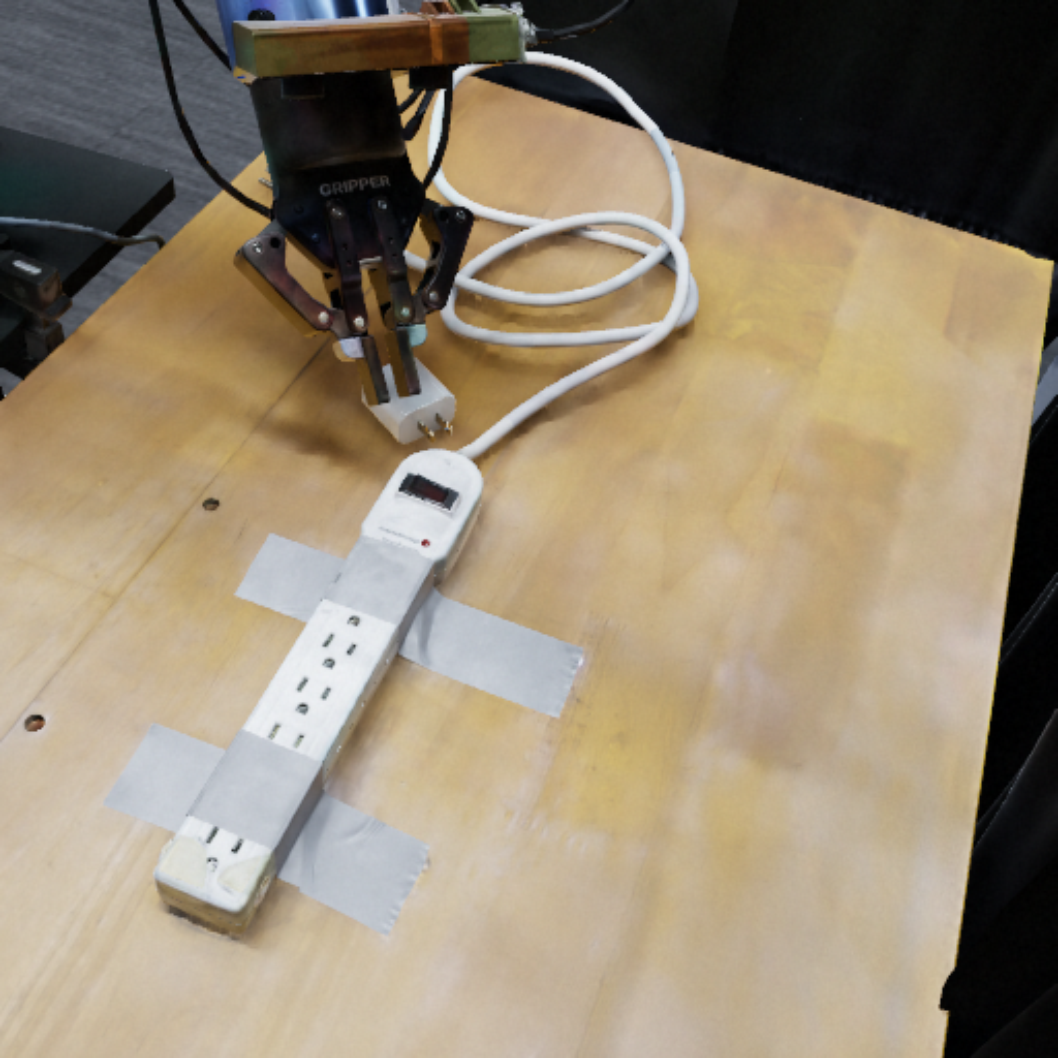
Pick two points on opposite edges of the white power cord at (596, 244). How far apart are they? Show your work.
Physical size ≈ 16.0 cm
Edges: (473, 259), (681, 234)
Apparent size = √((681 - 473)² + (259 - 234)²) = 209 px
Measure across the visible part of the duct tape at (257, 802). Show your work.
Physical size ≈ 15.0 cm
Edges: (136, 748), (417, 878)
Apparent size = √((417 - 136)² + (878 - 748)²) = 310 px
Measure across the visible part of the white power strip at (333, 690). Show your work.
Physical size ≈ 4.7 cm
Edges: (283, 662), (365, 709)
Apparent size = √((365 - 283)² + (709 - 662)²) = 95 px
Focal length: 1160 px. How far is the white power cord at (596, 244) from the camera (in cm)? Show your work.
Distance = focal length · physical size / apparent size = 1160 · 16.0 / 209 = 88.8 cm
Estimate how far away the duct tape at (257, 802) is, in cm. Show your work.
Distance = focal length · physical size / apparent size = 1160 · 15.0 / 310 = 56.1 cm
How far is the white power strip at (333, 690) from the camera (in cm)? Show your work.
Distance = focal length · physical size / apparent size = 1160 · 4.7 / 95 = 57.4 cm
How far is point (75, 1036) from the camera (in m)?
0.48
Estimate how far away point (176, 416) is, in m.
0.71
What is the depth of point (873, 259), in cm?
89.7
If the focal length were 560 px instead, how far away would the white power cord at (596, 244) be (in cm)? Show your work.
Distance = focal length · physical size / apparent size = 560 · 16.0 / 209 = 42.9 cm
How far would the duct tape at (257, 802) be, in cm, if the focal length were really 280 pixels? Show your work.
Distance = focal length · physical size / apparent size = 280 · 15.0 / 310 = 13.5 cm
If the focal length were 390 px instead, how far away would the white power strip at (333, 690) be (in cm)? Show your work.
Distance = focal length · physical size / apparent size = 390 · 4.7 / 95 = 19.3 cm
